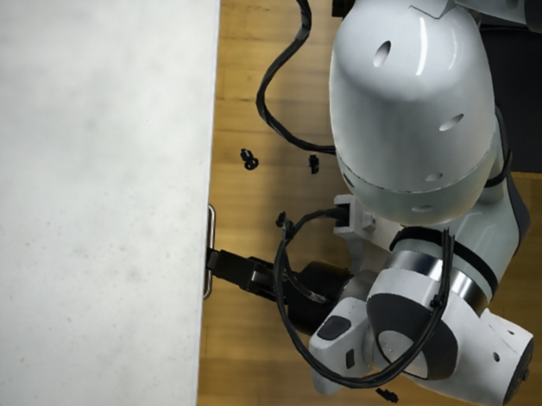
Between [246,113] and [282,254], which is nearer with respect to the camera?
[282,254]

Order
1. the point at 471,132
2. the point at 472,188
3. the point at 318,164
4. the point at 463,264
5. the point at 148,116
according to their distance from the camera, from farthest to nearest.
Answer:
the point at 148,116 > the point at 463,264 > the point at 318,164 > the point at 472,188 > the point at 471,132

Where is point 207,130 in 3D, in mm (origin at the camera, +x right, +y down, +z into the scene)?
(-62, -71, 1116)

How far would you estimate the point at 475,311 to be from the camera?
0.969m

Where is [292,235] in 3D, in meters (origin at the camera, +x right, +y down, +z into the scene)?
(0.017, 0.027, 0.929)

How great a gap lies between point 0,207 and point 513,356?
49.5 centimetres

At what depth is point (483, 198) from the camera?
96.9 centimetres

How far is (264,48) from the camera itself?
6.721ft

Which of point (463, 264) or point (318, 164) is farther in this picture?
point (463, 264)

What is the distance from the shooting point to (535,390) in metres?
1.924

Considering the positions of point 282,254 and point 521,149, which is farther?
point 521,149

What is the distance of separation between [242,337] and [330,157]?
35.1 centimetres

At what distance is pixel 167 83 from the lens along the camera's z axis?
1126mm

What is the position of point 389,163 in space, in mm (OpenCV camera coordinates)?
(76, -25, 731)

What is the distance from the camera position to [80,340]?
1.064 m

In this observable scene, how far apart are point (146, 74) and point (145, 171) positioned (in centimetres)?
9.9

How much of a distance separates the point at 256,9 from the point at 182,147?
1001 mm

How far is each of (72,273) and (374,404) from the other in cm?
94.4

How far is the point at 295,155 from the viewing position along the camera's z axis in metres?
2.005

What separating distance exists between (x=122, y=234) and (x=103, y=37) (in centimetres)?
20.0

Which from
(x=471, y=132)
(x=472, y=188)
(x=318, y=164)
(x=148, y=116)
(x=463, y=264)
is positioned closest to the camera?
(x=471, y=132)

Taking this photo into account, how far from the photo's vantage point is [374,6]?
0.702 meters

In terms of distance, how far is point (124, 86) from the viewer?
1123mm
